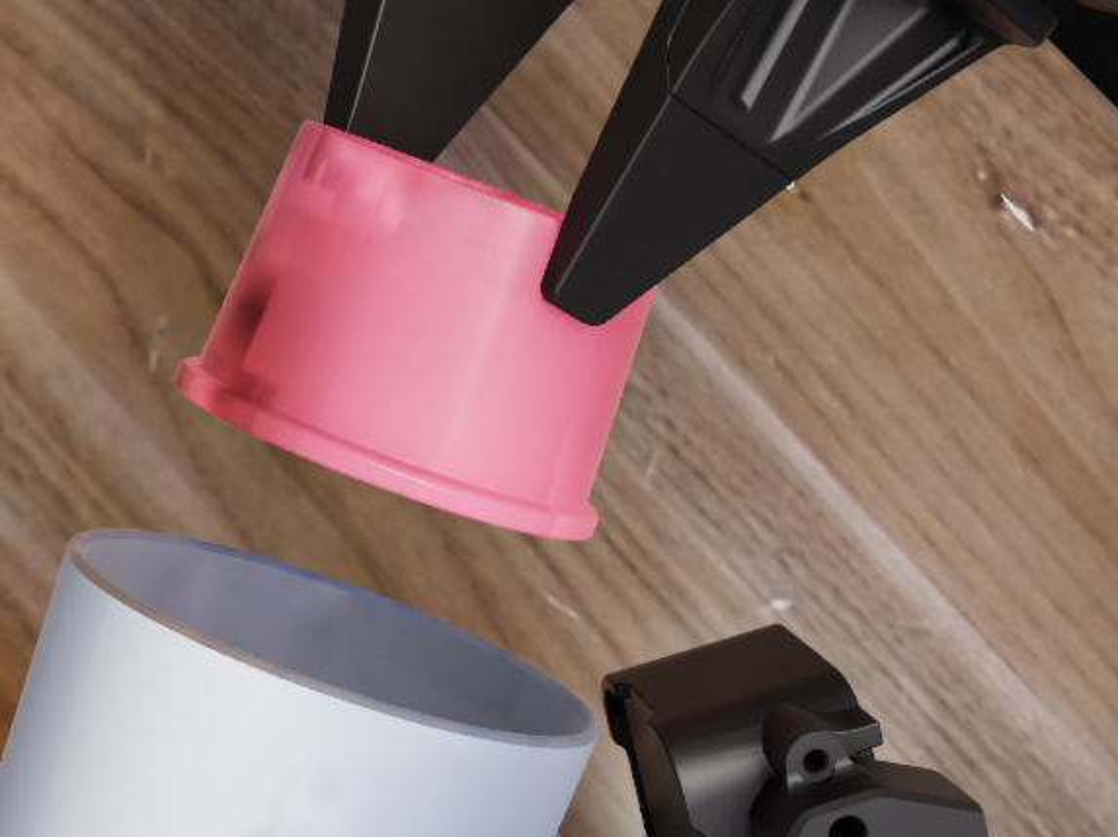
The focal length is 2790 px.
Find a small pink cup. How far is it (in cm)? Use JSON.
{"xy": [504, 424], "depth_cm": 40.1}
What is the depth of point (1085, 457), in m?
0.61
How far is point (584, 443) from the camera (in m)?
0.41
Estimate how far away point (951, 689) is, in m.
0.59
